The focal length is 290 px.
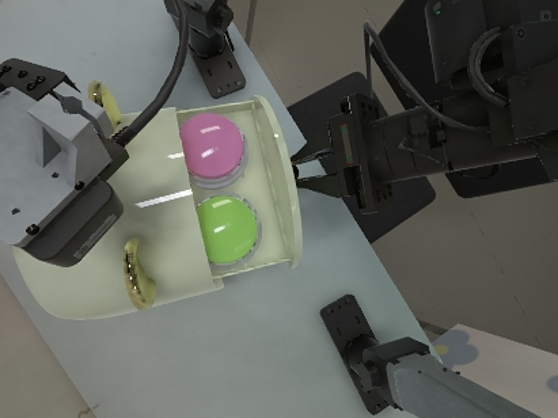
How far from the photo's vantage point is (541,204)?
160.0 centimetres

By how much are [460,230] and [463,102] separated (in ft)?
4.861

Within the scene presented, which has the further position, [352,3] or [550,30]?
[352,3]

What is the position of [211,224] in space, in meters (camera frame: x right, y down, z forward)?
(-0.068, 0.016, 0.286)

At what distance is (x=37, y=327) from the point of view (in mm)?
419

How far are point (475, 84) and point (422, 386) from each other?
30.3 cm

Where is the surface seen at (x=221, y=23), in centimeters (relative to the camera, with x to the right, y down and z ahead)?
(-8.2, -26.3, 41.5)

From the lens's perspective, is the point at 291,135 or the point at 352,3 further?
the point at 352,3

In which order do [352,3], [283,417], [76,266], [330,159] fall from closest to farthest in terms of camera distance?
[76,266] → [283,417] → [330,159] → [352,3]

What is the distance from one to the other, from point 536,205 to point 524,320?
1.942 feet

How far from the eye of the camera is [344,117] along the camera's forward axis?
0.819 feet

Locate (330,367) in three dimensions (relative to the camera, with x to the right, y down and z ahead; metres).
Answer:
(0.089, 0.278, 0.509)

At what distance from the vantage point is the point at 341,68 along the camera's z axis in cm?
144.9

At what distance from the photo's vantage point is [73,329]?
0.429 m

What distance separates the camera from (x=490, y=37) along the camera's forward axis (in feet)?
0.617

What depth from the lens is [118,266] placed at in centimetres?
24.2

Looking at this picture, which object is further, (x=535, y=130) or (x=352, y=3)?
(x=352, y=3)

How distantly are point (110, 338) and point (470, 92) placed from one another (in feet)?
1.780

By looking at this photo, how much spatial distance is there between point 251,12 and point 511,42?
104.1 centimetres

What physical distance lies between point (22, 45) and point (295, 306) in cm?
63.9

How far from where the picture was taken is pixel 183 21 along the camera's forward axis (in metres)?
0.167

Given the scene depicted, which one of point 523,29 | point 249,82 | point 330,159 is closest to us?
point 523,29

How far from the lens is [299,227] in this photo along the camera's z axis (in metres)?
0.284
